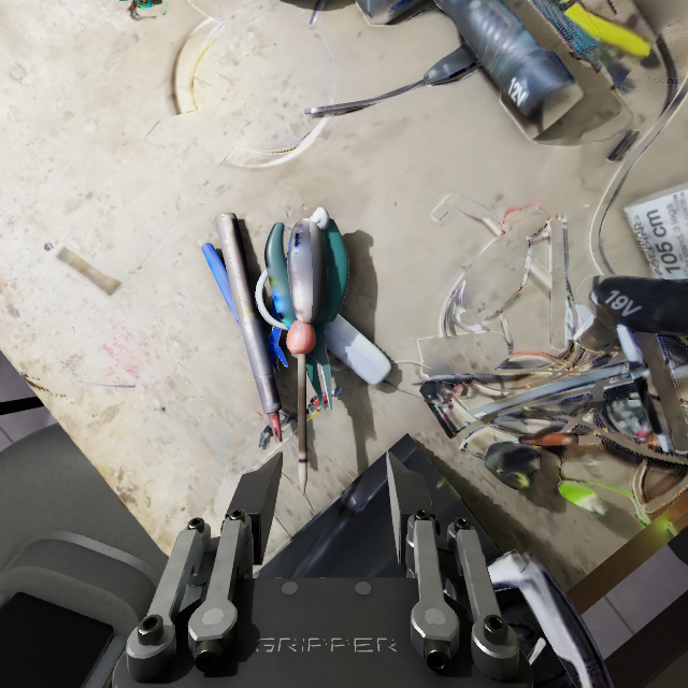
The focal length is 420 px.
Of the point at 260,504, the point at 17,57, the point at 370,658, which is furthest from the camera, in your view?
the point at 17,57

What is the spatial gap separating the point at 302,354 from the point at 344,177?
0.16m

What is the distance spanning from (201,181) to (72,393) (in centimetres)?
21.4

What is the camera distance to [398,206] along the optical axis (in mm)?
370

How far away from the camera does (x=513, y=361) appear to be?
0.40 meters

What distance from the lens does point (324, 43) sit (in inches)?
13.57

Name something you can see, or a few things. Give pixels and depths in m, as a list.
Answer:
- white carton (678, 240): 0.351 m
- cordless drill (540, 80): 0.321 m

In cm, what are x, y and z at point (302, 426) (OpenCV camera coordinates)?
(-3.1, 5.7, 32.6)

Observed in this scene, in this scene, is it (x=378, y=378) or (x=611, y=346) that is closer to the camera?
(x=378, y=378)

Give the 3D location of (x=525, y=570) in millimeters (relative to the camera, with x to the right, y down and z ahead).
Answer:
(105, 127, 265)

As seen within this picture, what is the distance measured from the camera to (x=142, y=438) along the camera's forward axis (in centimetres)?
37.9

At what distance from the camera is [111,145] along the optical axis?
1.122ft

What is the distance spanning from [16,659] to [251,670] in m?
0.68

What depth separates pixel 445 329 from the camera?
0.39m

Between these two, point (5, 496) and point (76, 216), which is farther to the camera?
point (5, 496)

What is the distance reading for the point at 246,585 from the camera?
12.5 cm

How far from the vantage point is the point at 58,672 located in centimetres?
58.3

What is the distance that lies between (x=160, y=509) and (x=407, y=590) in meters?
0.33
